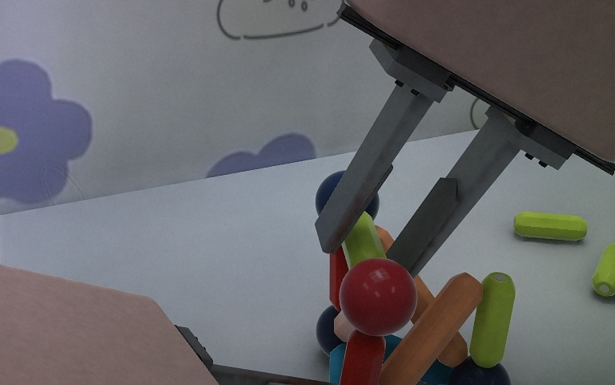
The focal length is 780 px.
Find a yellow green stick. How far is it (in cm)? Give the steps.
Location: (498, 314)
Edges: (483, 367), (501, 272)
Size in the image = √((501 - 483)² + (367 - 272)²) = 97 px
Actual size ≈ 5.1 cm
Distance from the camera = focal length · actual size / size in the image = 780 · 5.1 / 97 = 41.0 cm
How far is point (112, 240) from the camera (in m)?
0.561
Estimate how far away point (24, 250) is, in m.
0.549
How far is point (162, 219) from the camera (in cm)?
58.6
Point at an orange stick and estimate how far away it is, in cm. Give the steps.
Location: (443, 310)
Edges: (415, 322), (445, 346)
Size in the image = √((445 - 415)² + (346 - 322)²) = 38 px
Actual size ≈ 1.8 cm
Distance from the camera = focal length · actual size / size in the image = 780 · 1.8 / 38 = 36.9 cm
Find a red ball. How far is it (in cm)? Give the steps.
Location: (375, 288)
Edges: (378, 257), (378, 336)
Size in the image = 336 - 257 = 79 px
Actual size ≈ 3.3 cm
Distance from the camera = focal length · actual size / size in the image = 780 · 3.3 / 79 = 32.6 cm
